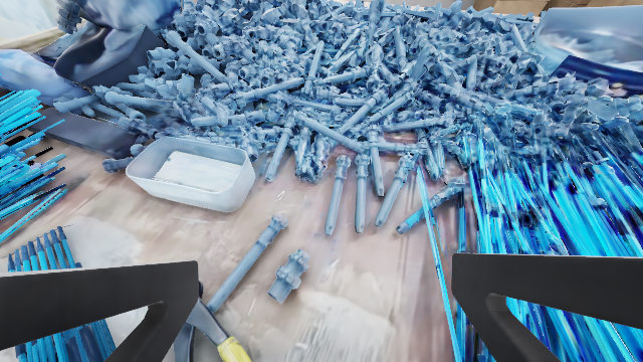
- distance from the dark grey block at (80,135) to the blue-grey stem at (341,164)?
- About 347 mm
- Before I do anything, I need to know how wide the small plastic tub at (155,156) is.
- About 72 mm
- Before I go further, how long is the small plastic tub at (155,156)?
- About 129 mm
